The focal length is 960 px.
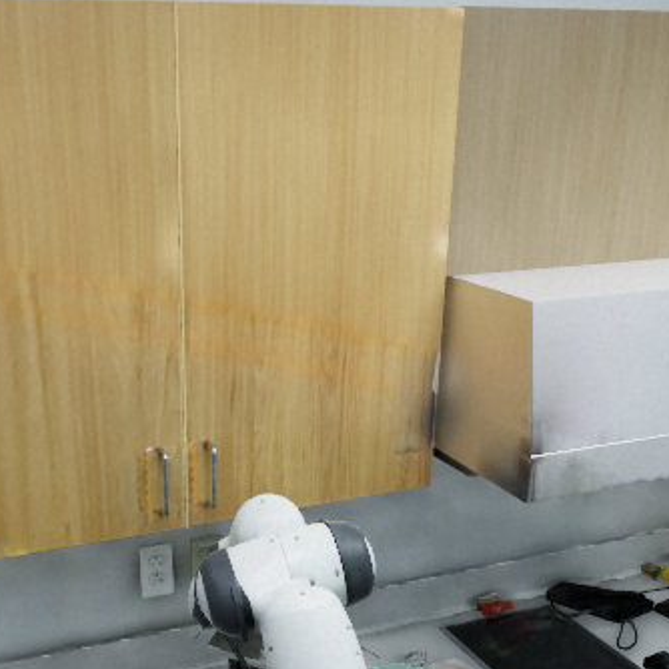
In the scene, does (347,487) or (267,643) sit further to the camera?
(347,487)

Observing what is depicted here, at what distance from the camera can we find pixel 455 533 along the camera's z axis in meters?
2.186

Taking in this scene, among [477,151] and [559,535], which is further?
[559,535]

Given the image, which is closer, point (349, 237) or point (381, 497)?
point (349, 237)

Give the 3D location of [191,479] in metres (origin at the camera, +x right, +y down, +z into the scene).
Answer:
(-0.223, 0.227, 1.466)

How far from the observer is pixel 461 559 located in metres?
2.212

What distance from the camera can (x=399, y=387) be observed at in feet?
5.250

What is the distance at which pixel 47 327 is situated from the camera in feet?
4.292

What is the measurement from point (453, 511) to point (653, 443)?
704mm

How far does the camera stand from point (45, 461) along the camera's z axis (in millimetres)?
1348

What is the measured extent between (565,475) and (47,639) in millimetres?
1035

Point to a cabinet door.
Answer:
[363,209]

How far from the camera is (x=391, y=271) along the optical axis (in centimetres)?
154.2

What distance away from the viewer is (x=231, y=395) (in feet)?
4.805

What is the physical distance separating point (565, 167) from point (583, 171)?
38 mm

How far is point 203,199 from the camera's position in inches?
54.15

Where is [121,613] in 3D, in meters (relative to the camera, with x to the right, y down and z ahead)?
(-0.427, 0.562, 1.850)

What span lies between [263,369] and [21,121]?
505 mm
